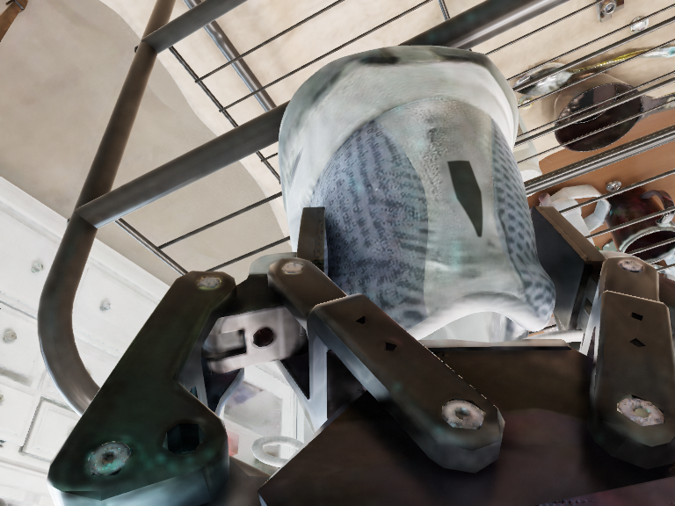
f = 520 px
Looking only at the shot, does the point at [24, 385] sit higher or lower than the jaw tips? lower
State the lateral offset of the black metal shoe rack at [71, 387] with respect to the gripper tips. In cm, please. 14.1 cm left
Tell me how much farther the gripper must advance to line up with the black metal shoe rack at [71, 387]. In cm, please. 1.7 cm
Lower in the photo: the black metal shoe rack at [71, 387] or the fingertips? the black metal shoe rack at [71, 387]
